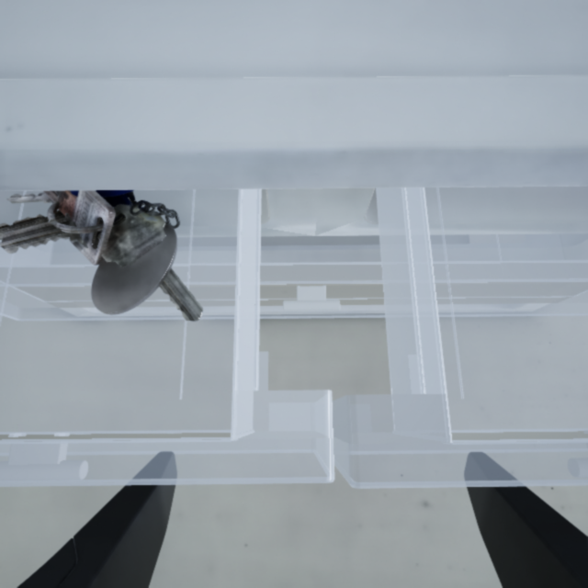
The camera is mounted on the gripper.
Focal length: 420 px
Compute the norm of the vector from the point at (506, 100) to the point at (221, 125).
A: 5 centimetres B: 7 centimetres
B
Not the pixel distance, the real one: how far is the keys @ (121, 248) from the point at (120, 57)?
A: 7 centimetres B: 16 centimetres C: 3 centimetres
A
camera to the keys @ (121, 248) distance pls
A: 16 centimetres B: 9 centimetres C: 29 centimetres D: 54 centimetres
A
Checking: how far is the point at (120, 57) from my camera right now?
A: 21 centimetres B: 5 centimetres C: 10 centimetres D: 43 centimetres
C
